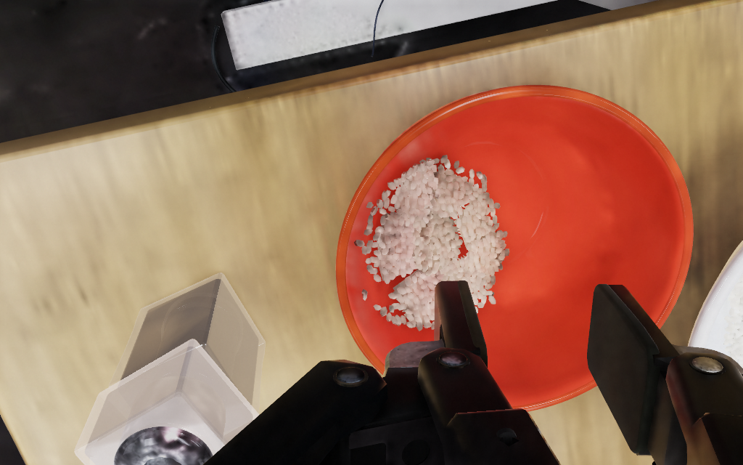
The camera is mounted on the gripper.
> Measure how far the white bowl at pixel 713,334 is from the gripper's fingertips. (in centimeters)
roughly 15.0 centimeters
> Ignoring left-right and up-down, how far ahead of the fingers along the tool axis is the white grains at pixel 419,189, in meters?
roughly 0.080 meters
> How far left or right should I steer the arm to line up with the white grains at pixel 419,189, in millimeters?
left 24 millimeters
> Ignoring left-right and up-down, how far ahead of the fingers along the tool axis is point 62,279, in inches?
roughly 3.3 inches
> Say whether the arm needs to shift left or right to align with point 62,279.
left
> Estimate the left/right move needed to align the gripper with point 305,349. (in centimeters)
left 6.7 centimeters
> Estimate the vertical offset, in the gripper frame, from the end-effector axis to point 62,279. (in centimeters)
down 2.7 centimeters
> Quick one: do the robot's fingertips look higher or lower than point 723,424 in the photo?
higher
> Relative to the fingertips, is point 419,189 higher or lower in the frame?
higher
